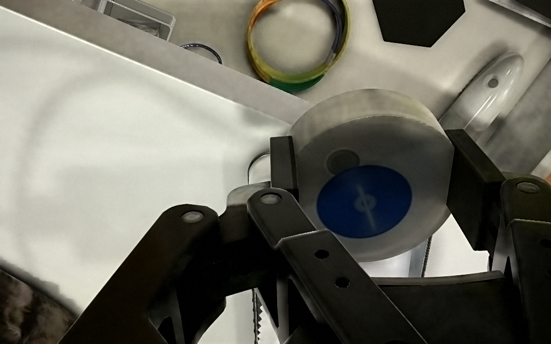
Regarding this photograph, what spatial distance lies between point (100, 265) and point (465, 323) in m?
0.211

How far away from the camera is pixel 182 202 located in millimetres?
243

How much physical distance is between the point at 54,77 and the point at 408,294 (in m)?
0.167

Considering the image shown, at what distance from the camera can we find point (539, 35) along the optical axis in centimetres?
35.7

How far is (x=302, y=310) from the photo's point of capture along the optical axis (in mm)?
106

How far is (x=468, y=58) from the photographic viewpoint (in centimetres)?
36.4

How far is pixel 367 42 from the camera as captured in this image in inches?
13.95

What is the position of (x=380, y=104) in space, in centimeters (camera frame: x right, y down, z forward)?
(3.1, -2.0, 15.3)

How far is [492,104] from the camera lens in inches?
13.81

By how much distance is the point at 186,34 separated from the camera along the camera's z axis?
1.134 feet

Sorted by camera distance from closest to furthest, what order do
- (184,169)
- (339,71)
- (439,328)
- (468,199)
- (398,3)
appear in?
(439,328)
(468,199)
(184,169)
(398,3)
(339,71)

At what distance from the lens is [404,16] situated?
1.126 ft

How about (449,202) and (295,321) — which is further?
(449,202)

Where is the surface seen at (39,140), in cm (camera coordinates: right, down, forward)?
(-10.0, -1.4, 22.2)

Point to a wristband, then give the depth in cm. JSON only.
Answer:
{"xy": [297, 77], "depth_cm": 35.1}

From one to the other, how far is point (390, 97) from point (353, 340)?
9.7cm

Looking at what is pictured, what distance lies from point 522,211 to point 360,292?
51 mm
